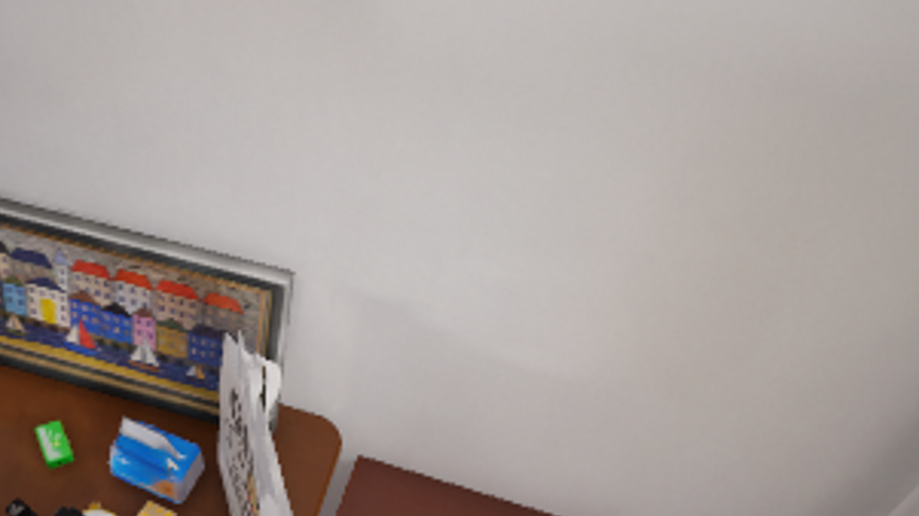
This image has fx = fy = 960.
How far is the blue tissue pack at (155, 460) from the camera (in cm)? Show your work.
Physical size ≈ 15.5 cm
Edges: (113, 441), (197, 479)
Size in pixels = √((197 - 113)² + (479 - 441)²) = 92 px
Depth = focal length · physical size / size in pixels = 960 · 15.5 / 92 = 161.7 cm
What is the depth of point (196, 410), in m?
1.731
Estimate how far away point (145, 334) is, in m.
1.667
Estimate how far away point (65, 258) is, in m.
1.603
